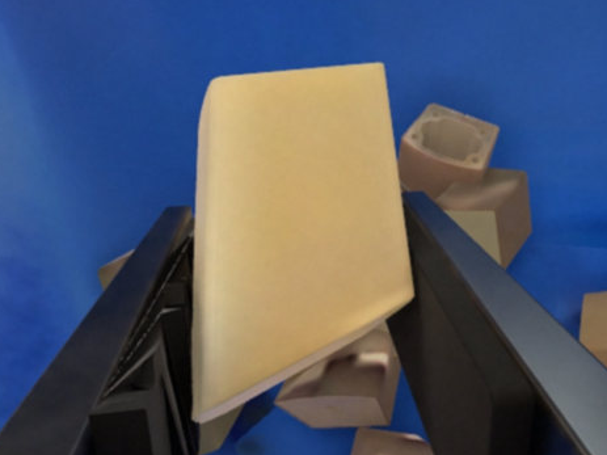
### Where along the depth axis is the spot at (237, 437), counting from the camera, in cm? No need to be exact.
It's roughly 22 cm from the lens.

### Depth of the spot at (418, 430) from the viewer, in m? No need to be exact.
It's roughly 0.21 m from the lens.

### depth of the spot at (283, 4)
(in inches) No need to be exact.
I'd estimate 10 in.

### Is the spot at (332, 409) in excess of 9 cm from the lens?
Yep.

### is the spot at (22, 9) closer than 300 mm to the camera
Yep.

